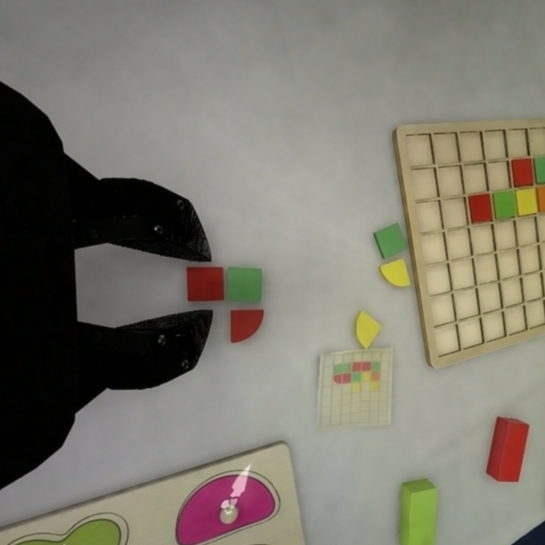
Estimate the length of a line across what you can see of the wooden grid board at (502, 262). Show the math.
Actual size ≈ 21.9 cm
Opposite edges: (481, 121), (514, 343)
Apparent size = √((514 - 481)² + (343 - 121)²) = 224 px
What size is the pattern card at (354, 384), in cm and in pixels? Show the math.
Actual size ≈ 6.9 cm
Opposite edges: (353, 427), (355, 350)
Apparent size = √((355 - 353)² + (427 - 350)²) = 77 px
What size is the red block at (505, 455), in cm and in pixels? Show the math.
Actual size ≈ 6.2 cm
Opposite edges: (501, 481), (513, 419)
Apparent size = √((513 - 501)² + (481 - 419)²) = 63 px
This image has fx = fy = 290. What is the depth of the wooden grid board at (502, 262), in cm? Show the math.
Distance from the camera = focal length × actual size / apparent size = 290 × 21.9 / 224 = 28.4 cm
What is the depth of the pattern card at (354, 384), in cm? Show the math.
Distance from the camera = focal length × actual size / apparent size = 290 × 6.9 / 77 = 26.0 cm
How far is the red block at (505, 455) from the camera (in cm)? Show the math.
Distance from the camera = focal length × actual size / apparent size = 290 × 6.2 / 63 = 28.5 cm
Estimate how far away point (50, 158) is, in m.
0.065
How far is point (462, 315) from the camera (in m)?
0.275
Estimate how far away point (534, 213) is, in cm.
29.5
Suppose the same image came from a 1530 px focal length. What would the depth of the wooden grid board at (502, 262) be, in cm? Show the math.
Distance from the camera = focal length × actual size / apparent size = 1530 × 21.9 / 224 = 149.6 cm
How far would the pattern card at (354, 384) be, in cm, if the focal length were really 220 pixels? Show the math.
Distance from the camera = focal length × actual size / apparent size = 220 × 6.9 / 77 = 19.7 cm
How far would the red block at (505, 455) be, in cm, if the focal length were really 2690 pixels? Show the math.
Distance from the camera = focal length × actual size / apparent size = 2690 × 6.2 / 63 = 264.7 cm
